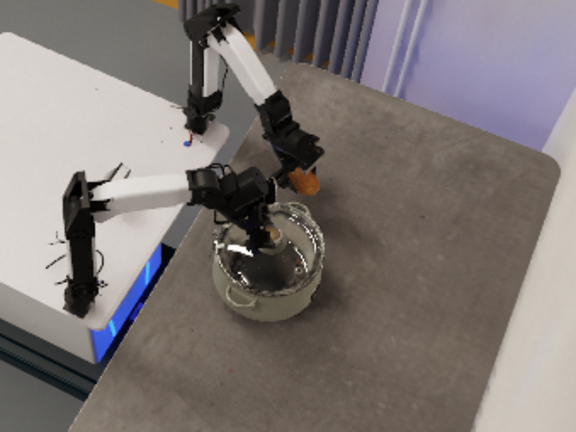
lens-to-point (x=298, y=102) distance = 2.4 meters
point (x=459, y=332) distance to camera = 2.1 meters
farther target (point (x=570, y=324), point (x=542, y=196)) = point (x=542, y=196)
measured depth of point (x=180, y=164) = 2.3 meters
